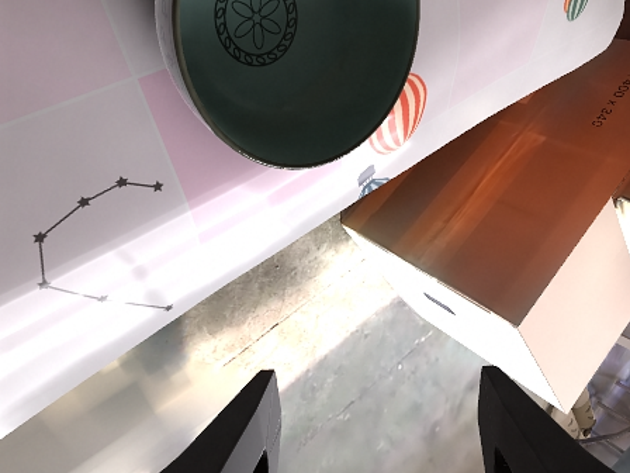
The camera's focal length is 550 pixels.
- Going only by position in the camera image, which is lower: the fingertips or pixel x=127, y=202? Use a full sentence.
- In the camera image, the fingertips appear lower than pixel x=127, y=202.
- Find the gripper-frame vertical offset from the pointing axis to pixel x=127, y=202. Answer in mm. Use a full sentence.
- The up/down move of the end effector in its own frame that lines it up with pixel x=127, y=202 is 23 mm down.
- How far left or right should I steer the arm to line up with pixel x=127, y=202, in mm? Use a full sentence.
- Seen from the wrist camera, pixel x=127, y=202 is offset from the fingertips by 107 mm left.
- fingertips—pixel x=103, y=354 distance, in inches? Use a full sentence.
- The separation between the fingertips and pixel x=103, y=354 measures 8.8 in.
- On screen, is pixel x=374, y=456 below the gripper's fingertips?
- Yes.
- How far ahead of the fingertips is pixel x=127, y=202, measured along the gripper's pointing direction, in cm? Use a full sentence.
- The fingertips would draw level with pixel x=127, y=202 after a forward move of 13.4 cm.
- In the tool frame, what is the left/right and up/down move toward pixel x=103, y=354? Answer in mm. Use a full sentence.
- In the gripper's frame, pointing the fingers straight at pixel x=103, y=354 calls for a shift of 138 mm left and 111 mm down.
